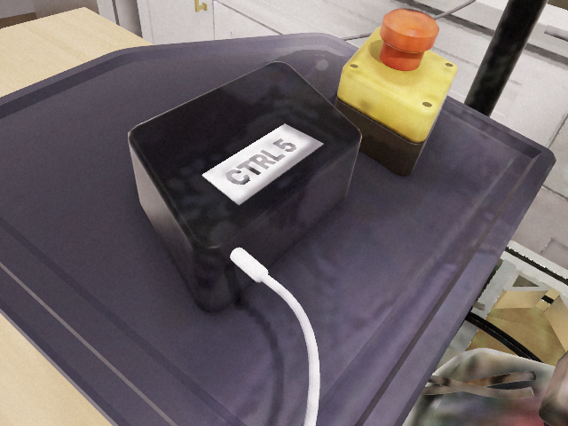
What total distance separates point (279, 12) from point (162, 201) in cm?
93.9

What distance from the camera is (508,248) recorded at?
50.5 centimetres

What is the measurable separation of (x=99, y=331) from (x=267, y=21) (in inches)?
39.42

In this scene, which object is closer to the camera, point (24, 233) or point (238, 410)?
point (238, 410)

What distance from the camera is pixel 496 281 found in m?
0.468

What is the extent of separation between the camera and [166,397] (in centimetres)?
19.8

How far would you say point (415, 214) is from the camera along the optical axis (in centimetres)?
29.4

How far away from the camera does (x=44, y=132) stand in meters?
0.316

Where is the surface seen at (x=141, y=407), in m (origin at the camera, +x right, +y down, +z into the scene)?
(-0.060, 0.082, 0.187)

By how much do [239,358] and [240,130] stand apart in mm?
122

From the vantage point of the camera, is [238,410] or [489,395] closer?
[238,410]

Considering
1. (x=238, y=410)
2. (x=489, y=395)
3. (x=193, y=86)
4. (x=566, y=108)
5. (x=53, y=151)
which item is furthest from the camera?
(x=566, y=108)

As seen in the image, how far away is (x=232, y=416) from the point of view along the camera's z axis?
0.192 m

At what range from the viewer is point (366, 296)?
242mm

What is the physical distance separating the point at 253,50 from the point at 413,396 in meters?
0.363

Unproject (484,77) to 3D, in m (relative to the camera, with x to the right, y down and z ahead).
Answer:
(0.205, -0.139, 0.454)

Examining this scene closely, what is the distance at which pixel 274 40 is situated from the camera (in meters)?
0.455
